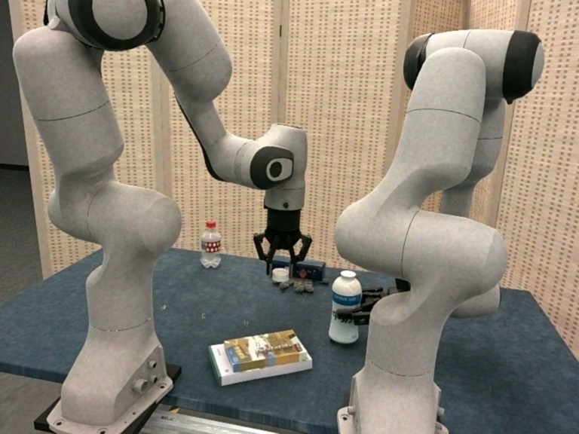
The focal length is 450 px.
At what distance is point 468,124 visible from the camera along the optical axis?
631 mm

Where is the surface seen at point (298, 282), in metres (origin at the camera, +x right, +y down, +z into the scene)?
(0.026, 0.195, 1.321)

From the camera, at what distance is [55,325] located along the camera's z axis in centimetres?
106.1

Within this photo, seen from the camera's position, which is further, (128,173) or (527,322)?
(128,173)

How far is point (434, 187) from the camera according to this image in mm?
658

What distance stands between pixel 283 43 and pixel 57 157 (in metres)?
1.385

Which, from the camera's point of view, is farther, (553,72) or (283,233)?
(553,72)

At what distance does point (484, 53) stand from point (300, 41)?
124.0 cm

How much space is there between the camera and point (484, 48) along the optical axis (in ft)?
2.260

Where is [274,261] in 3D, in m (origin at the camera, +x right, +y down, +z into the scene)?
(-0.045, 0.135, 1.367)

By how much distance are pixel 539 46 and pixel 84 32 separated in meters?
0.646

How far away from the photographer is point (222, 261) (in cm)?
147.9

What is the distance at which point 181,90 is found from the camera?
2.408 ft

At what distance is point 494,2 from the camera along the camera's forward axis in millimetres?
1606

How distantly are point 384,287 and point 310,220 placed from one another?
0.698m

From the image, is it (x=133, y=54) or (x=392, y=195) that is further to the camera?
(x=133, y=54)

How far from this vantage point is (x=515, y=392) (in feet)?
2.933
